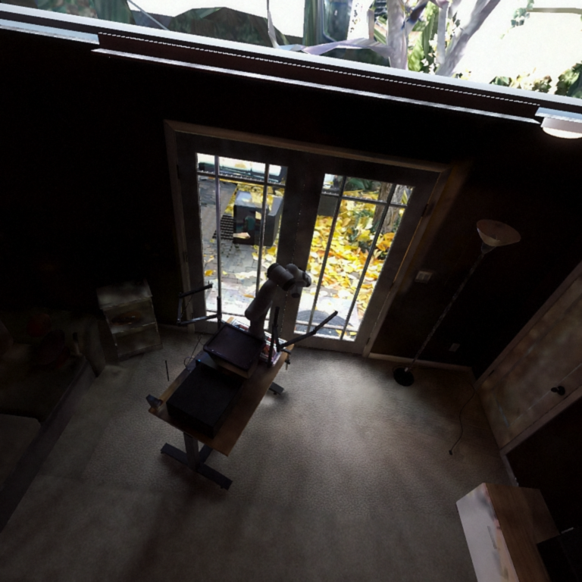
distance from the floor lamp at (506, 235) to the dark tapered bin at (226, 339)? Reply in plain English.
Roughly 2.08 meters in a straight line.
If you stretched a string from the side table at (132, 338) straight to the black rectangular box at (211, 393), how long would it be? Reply in plain English.
Straight line: 1.61 meters.
Which of these two is further from the camera: the black rectangular box at (211, 393), the side table at (132, 338)? Reply in plain English.
The side table is further.
Please report the distance between the lens and the floor lamp at (506, 235). Reply in plain English.
Somewhere near 2.29 meters.
quick q: pixel (464, 344) farther from cam than the dark tapered bin at (226, 339)? True or false?
True
If you stretched a string from pixel (464, 344) straight to pixel (168, 112), how long would it be? Reply in plain English.
I get 3.29 meters.
Between pixel (465, 150) and pixel (335, 439), what's the distance? Reply in plain English.
About 2.43 meters.
Give me the depth of pixel (392, 174). Reply in plain English.
I'd say 2.28 meters.
